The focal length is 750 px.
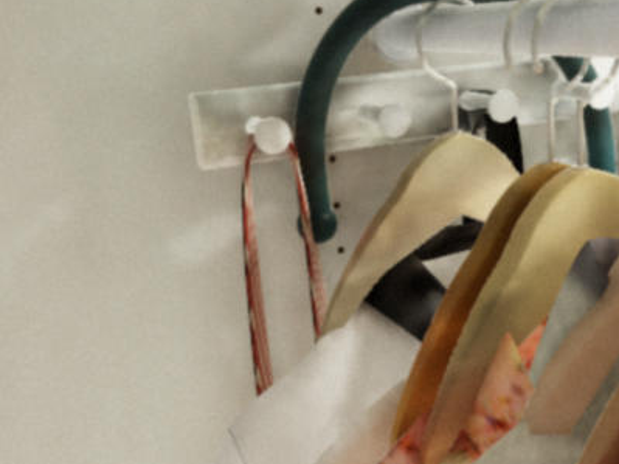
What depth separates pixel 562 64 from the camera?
18.65 inches

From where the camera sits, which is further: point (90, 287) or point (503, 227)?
point (90, 287)

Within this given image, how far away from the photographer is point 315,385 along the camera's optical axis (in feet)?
1.310

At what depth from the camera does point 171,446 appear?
0.516 m

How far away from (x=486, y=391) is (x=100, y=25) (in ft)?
0.998

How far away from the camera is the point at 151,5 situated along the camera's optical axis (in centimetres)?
44.6

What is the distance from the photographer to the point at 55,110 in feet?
1.465

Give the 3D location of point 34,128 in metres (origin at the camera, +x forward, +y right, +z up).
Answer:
(0.446, -0.156, 0.060)

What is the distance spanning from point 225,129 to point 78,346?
16.6 centimetres

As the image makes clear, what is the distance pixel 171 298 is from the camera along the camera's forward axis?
0.492 meters

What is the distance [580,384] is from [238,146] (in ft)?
0.864

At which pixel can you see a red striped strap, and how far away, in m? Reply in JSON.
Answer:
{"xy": [258, 328], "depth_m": 0.450}

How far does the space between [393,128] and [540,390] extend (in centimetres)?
20.6

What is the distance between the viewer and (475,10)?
366mm

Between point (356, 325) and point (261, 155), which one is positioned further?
point (261, 155)

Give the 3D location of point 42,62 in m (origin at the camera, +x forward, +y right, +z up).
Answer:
(0.439, -0.150, 0.096)

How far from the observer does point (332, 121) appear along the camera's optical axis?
0.461 metres
